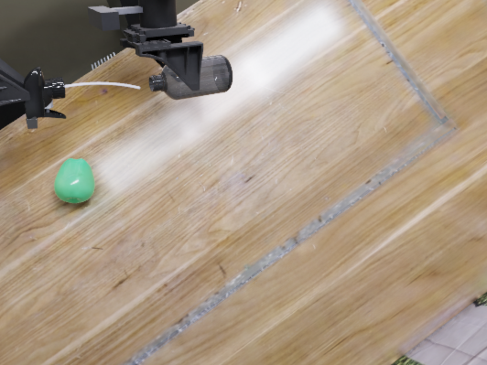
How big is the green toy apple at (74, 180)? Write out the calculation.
Real span ≈ 7.6 cm
Endpoints: (74, 159), (74, 202)
Span in the image = 202 - 159 = 43 px
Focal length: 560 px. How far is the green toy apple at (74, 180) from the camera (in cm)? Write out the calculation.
Depth = focal length * real span / span in the image = 560 * 7.6 / 43 = 99.0 cm
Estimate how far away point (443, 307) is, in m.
0.99
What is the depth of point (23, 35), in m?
1.95
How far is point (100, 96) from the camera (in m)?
1.04
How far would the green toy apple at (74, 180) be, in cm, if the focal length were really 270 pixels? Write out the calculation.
Depth = focal length * real span / span in the image = 270 * 7.6 / 43 = 47.7 cm
